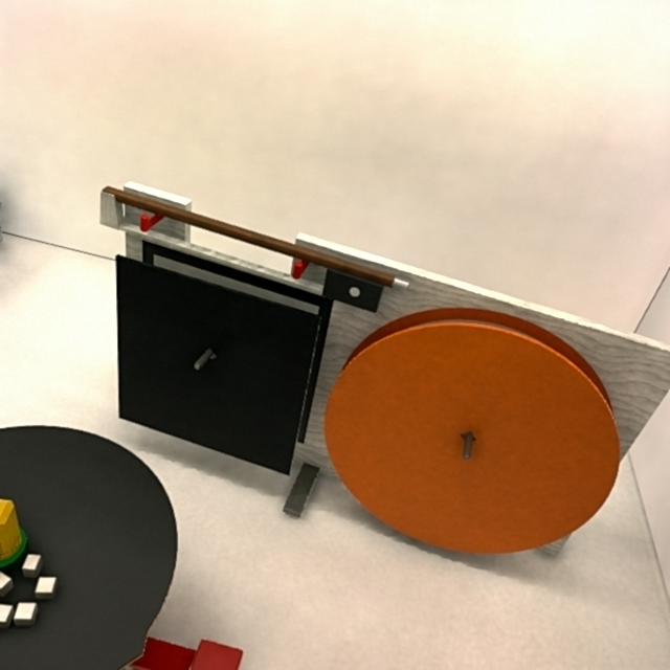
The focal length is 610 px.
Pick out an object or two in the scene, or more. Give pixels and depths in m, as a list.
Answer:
- round plate (381, 418): 0.408 m
- square plate (260, 397): 0.422 m

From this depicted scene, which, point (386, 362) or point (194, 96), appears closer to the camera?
point (386, 362)

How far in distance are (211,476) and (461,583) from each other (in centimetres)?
20.4

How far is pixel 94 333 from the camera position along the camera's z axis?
592 mm

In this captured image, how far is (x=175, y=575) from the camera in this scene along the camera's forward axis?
1.352 feet

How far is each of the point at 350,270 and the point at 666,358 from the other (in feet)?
0.633

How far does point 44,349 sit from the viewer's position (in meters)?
0.562

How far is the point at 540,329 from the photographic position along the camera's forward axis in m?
0.373

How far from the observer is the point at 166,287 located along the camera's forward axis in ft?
1.302

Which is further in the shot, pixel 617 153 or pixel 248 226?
pixel 248 226

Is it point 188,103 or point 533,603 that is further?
point 188,103

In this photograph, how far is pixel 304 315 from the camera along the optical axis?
1.244 ft

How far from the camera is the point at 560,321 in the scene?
1.203 ft

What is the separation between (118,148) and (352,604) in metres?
0.482

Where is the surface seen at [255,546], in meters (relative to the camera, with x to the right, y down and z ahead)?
(-0.057, 0.152, 0.440)

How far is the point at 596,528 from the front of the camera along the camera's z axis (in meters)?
0.508

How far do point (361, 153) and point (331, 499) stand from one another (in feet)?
1.045

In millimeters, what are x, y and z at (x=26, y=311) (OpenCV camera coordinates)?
(-302, -23, 600)
